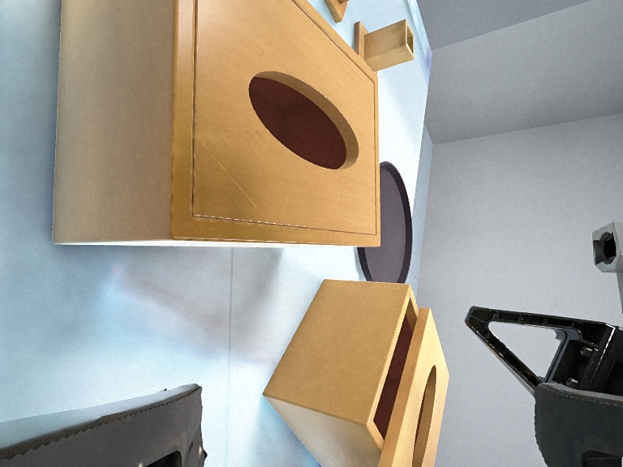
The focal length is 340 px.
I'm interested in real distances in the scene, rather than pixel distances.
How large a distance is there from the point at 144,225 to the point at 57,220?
0.214 feet

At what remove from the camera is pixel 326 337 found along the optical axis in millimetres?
273

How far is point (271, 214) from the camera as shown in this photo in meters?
0.140

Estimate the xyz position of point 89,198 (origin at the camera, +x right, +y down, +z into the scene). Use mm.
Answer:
(-84, -13, 130)

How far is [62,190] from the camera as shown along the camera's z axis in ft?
0.470

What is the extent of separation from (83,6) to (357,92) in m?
0.141

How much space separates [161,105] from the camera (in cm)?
10.7

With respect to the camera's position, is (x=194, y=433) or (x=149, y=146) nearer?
(x=194, y=433)

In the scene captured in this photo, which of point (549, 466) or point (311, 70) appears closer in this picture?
point (549, 466)

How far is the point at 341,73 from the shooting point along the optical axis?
0.641 ft

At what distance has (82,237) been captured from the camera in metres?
0.132

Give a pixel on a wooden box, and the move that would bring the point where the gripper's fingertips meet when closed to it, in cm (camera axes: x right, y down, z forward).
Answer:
(111,159), offset (-8.3, -6.5, 4.9)

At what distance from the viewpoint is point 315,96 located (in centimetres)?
18.0

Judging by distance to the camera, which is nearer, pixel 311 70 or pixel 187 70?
pixel 187 70

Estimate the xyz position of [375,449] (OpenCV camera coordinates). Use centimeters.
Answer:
(4.2, 14.2, 22.6)

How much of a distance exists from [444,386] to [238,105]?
0.328 meters

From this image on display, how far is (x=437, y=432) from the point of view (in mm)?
309

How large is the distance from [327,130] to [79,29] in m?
0.155
